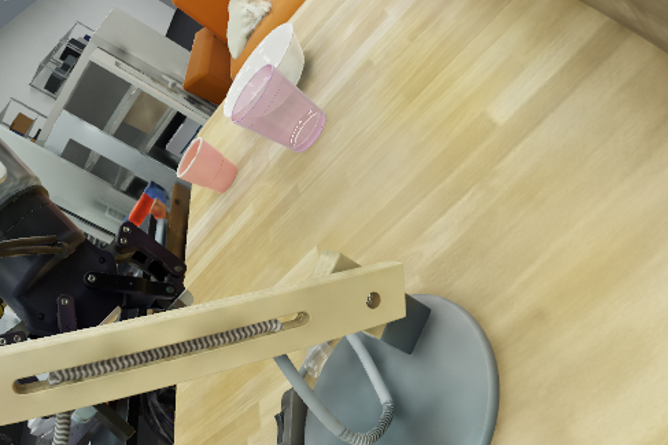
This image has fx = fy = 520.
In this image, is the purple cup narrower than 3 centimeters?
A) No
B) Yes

A) No

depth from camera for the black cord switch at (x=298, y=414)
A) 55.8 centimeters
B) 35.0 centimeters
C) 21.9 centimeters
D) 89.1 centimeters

B) 35.0 centimeters

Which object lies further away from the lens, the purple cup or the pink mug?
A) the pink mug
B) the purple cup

A) the pink mug

